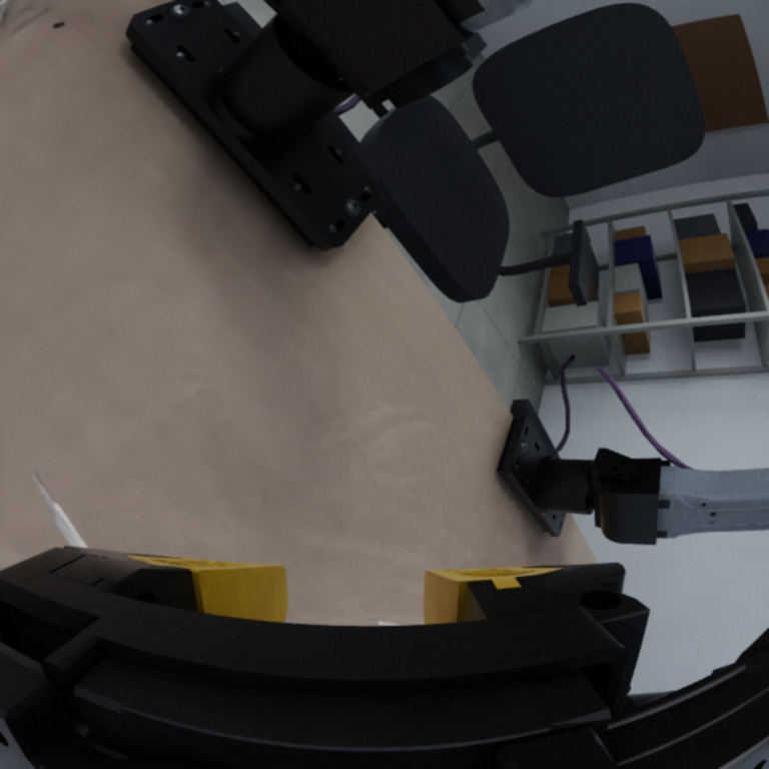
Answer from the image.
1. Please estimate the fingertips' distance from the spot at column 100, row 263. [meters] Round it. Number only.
0.18
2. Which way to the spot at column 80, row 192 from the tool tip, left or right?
left
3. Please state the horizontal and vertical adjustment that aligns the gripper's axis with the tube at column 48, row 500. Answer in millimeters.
left 133; up 14
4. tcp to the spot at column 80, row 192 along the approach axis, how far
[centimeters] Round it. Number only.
2
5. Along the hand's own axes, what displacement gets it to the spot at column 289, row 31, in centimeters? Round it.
left 3; up 23; forward 1
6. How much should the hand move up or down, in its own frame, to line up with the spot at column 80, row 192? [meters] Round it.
up 0.16
